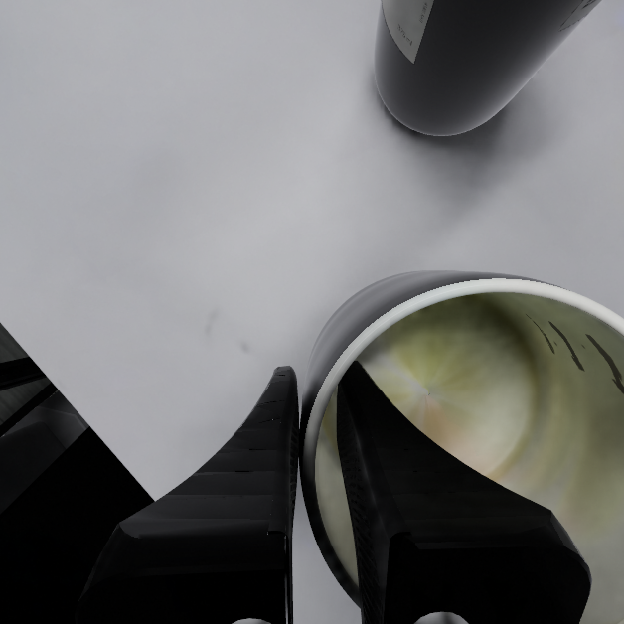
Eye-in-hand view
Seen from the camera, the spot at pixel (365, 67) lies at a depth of 19.1 cm.
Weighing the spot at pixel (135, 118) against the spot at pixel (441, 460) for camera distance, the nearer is the spot at pixel (441, 460).
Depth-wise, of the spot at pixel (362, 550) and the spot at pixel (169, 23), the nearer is the spot at pixel (362, 550).
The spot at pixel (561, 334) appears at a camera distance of 13.1 cm.
